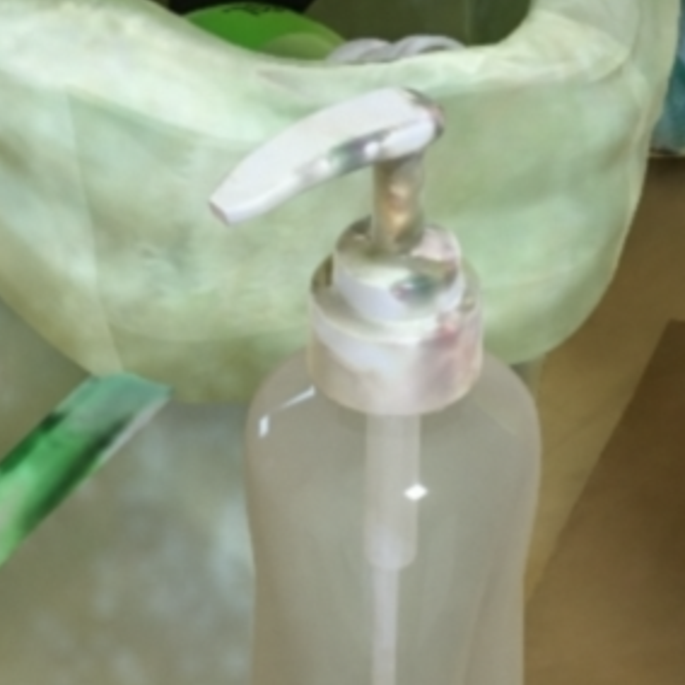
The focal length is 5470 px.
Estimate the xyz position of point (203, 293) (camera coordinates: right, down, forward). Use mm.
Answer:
(-24, -9, 963)

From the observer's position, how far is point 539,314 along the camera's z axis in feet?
3.282

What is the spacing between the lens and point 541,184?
98.7cm

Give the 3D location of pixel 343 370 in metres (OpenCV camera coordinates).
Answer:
(0.000, 0.005, 0.891)

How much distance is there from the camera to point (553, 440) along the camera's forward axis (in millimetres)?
1222

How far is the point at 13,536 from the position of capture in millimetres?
1003

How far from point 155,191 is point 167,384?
0.136ft

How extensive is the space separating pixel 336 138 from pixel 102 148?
0.319 ft

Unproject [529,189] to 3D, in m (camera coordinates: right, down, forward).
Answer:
(0.034, -0.028, 0.987)

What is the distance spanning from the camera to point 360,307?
88.7 centimetres

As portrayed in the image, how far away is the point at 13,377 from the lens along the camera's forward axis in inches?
40.73

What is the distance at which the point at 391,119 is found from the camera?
0.868 meters

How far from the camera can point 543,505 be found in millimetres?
1205

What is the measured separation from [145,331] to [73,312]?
1.3cm

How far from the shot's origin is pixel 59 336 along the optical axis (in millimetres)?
973
